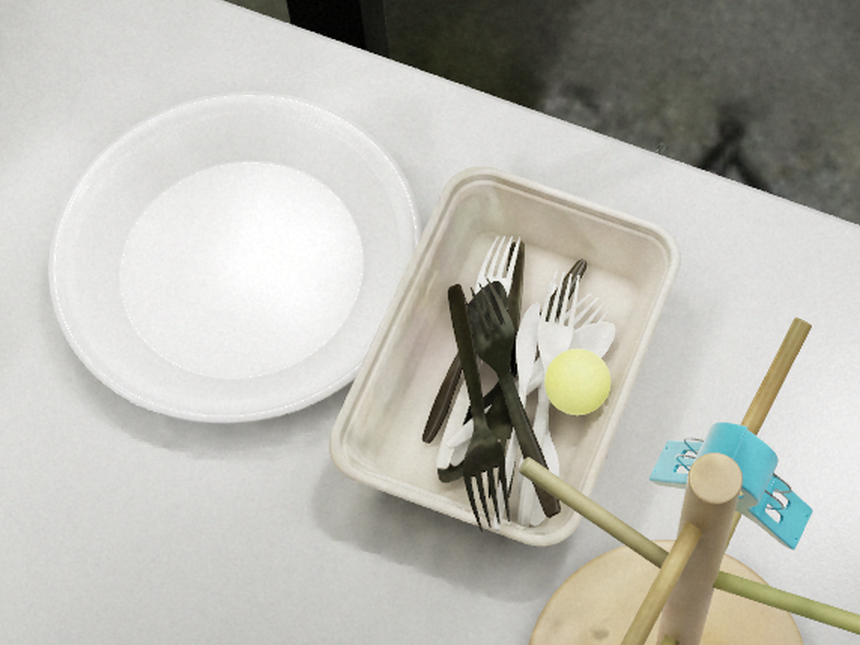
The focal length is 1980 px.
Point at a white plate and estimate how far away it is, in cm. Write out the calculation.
Pixel: (209, 196)
Edges: (153, 411), (298, 98)
Apparent size = √((298 - 153)² + (411 - 98)²) = 345 px
Real size ≈ 22.7 cm
Distance from the camera = focal length · real size / apparent size = 1980 · 22.7 / 345 = 130.3 cm
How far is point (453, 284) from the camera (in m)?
1.250
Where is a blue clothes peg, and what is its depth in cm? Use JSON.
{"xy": [752, 448], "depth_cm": 86.9}
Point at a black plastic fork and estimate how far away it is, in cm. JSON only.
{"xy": [489, 454], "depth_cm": 115.4}
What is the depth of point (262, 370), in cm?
122.1
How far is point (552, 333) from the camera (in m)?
1.224
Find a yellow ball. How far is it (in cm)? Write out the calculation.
Pixel: (576, 379)
Edges: (544, 381), (610, 381)
Apparent size = 610 - 544 = 66 px
Real size ≈ 3.9 cm
Distance from the camera = focal length · real size / apparent size = 1980 · 3.9 / 66 = 117.0 cm
